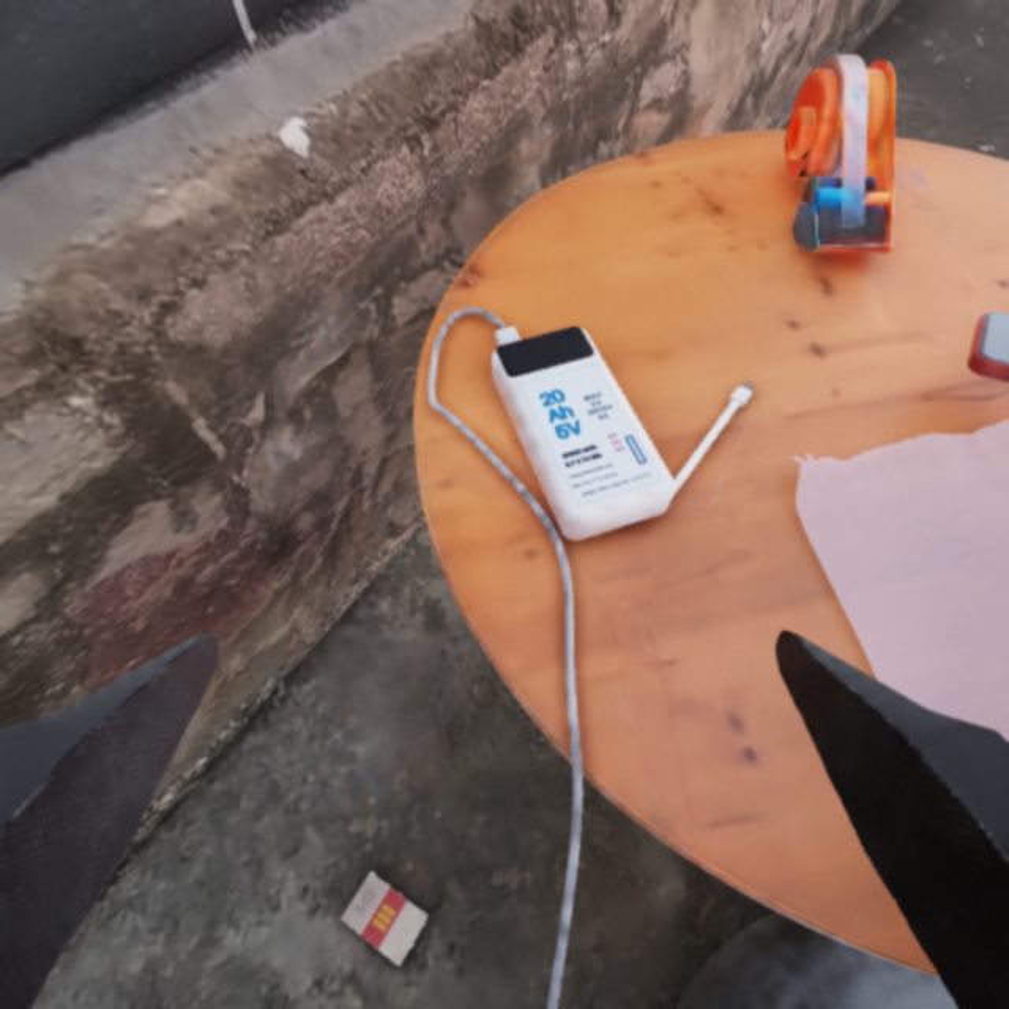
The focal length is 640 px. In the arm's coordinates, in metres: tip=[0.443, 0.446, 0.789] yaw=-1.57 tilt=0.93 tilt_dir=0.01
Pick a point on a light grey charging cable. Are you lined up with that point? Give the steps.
Light grey charging cable: pixel (571, 710)
Spot straight below the gripper: (514, 855)
Offset right in the picture ≈ 0.032 m
Offset up in the picture ≈ 0.035 m
Picture right, in the arm's axes = (cos(yaw), sin(yaw)) = (cos(-1.57), sin(-1.57)) = (0.001, -1.000)
Picture up, in the arm's axes = (-sin(yaw), cos(yaw)) = (1.000, 0.001)
Move = offset right × picture right + offset up × picture up = 0.032 × (0.001, -1.000) + 0.035 × (1.000, 0.001) = (0.035, -0.032) m
Target = tip + move = (0.443, 0.446) + (0.035, -0.032) = (0.478, 0.414) m
Distance to move = √(0.035² + (-0.032)²) = 0.047 m
Lined up (within 0.02 m)? 0.047 ≥ 0.02, so no
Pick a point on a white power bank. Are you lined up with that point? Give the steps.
White power bank: pixel (593, 450)
Spot straight below the gripper: (514, 855)
Offset right in the picture ≈ 0.052 m
Offset up in the picture ≈ 0.184 m
Picture right, in the arm's axes = (cos(yaw), sin(yaw)) = (cos(-1.57), sin(-1.57)) = (0.001, -1.000)
Picture up, in the arm's axes = (-sin(yaw), cos(yaw)) = (1.000, 0.001)
Move = offset right × picture right + offset up × picture up = 0.052 × (0.001, -1.000) + 0.184 × (1.000, 0.001) = (0.184, -0.052) m
Target = tip + move = (0.443, 0.446) + (0.184, -0.052) = (0.627, 0.394) m
Distance to move = √(0.184² + (-0.052)²) = 0.191 m
Lined up (within 0.02 m)? 0.191 ≥ 0.02, so no
